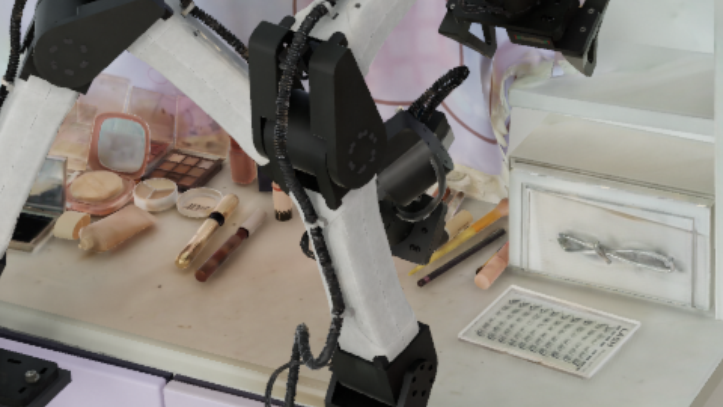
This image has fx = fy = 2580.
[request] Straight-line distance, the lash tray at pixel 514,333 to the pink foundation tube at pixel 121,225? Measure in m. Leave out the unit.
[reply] 0.46
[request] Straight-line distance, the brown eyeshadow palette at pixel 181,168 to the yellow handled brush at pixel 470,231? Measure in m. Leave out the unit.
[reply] 0.35
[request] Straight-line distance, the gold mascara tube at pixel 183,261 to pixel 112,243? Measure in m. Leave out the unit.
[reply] 0.09
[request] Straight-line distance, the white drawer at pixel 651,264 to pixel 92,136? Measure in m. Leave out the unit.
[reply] 0.66
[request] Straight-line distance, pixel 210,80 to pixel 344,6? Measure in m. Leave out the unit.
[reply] 0.32
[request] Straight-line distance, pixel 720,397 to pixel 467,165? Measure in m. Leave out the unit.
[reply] 0.39
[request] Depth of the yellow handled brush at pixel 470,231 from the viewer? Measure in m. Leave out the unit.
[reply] 2.66
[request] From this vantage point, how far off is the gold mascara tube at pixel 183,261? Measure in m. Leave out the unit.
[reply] 2.63
